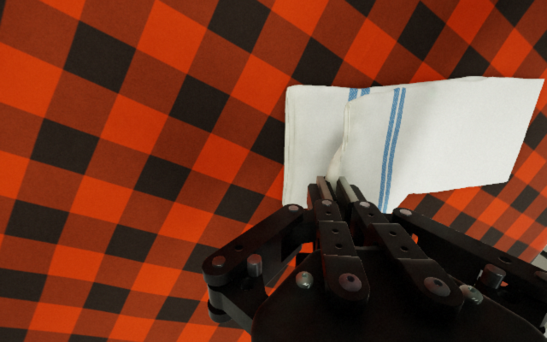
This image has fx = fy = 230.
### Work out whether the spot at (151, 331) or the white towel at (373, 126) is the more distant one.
the spot at (151, 331)

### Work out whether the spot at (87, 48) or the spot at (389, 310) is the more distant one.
the spot at (87, 48)

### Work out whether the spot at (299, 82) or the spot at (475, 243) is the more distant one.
the spot at (299, 82)

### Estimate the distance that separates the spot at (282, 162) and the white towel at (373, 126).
about 101 mm

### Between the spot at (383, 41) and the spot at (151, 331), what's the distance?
about 428 mm

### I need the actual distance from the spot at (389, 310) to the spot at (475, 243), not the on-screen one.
about 58 mm

